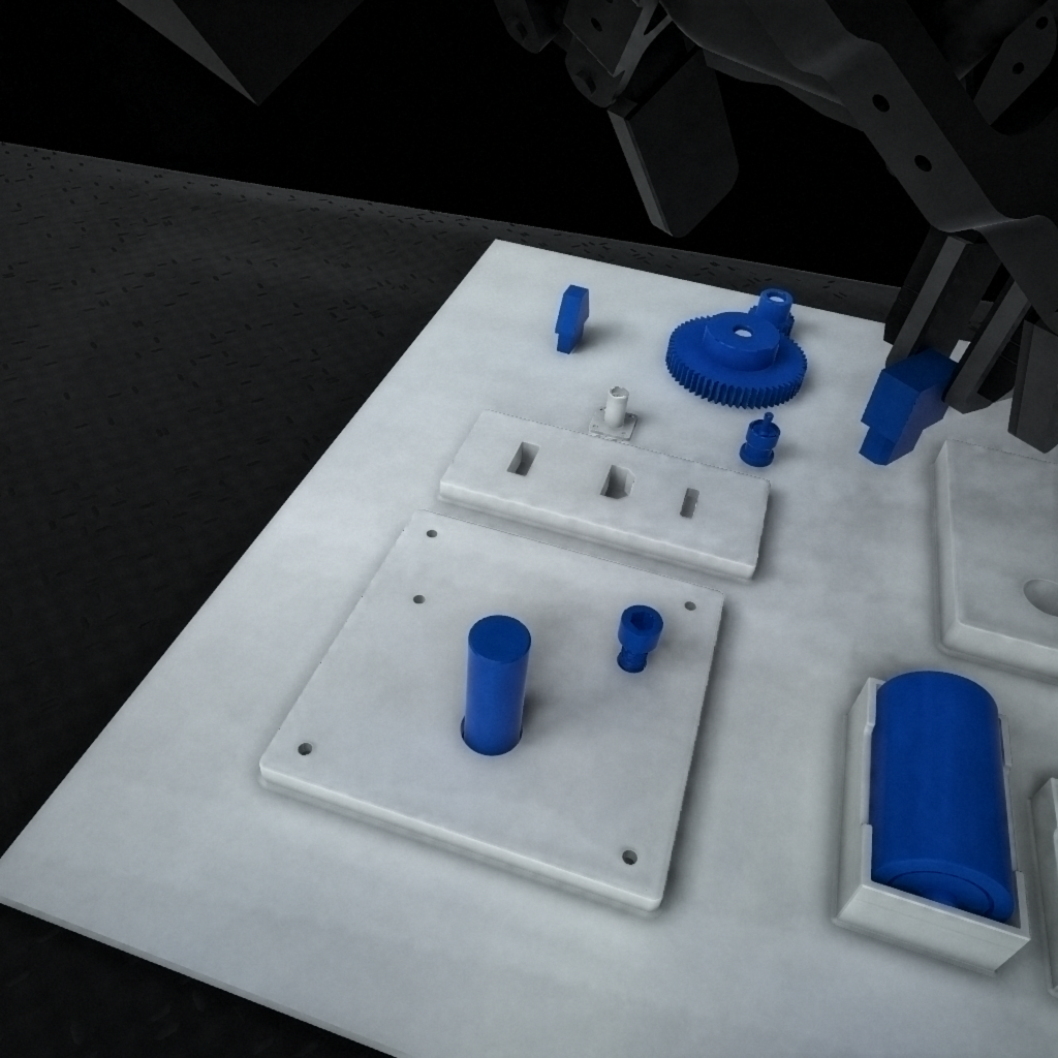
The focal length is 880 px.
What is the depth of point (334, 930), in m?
0.213
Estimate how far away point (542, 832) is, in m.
0.227
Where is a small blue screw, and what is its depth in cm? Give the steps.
Location: (647, 627)
Endpoints: (618, 634), (657, 644)
Apparent size = √((657 - 618)² + (644 - 634)²) = 40 px
Real size ≈ 1.2 cm
Distance from the camera = focal length × real size / apparent size = 880 × 1.2 / 40 = 26.4 cm
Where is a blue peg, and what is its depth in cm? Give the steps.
Location: (493, 662)
Endpoints: (466, 684), (525, 686)
Apparent size = √((525 - 466)² + (686 - 684)²) = 59 px
Real size ≈ 1.5 cm
Distance from the camera = focal length × real size / apparent size = 880 × 1.5 / 59 = 22.4 cm
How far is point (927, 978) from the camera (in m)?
0.215
